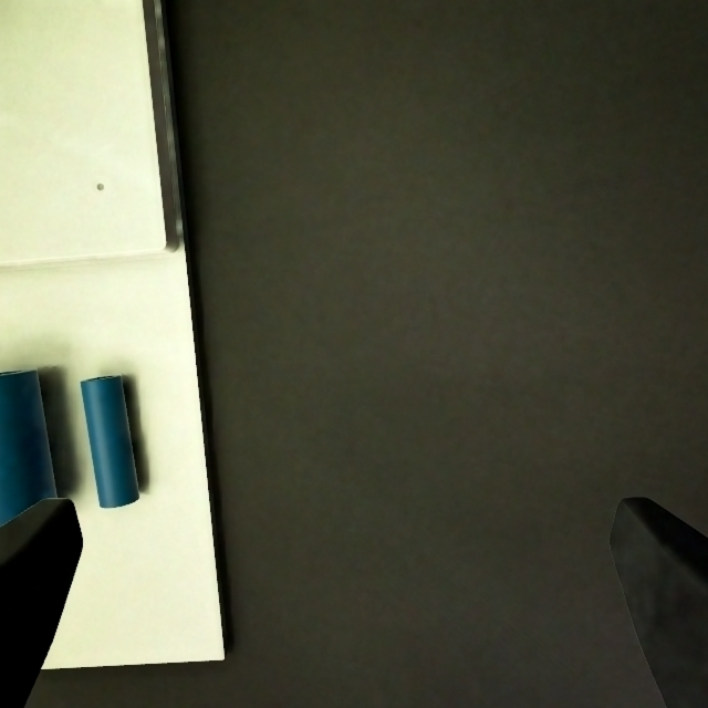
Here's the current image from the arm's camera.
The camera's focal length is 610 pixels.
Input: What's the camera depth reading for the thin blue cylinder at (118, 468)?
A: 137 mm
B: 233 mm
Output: B
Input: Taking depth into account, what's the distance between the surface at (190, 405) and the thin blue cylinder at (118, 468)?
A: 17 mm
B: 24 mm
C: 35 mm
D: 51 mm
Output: C
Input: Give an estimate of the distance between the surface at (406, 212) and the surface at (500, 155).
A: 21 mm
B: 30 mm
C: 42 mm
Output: C
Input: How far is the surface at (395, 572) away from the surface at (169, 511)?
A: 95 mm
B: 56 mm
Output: A
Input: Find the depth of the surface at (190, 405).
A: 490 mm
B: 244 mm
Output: B
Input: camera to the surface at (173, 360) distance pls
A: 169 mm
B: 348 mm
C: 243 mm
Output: C
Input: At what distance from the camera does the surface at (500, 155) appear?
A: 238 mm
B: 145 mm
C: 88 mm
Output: A
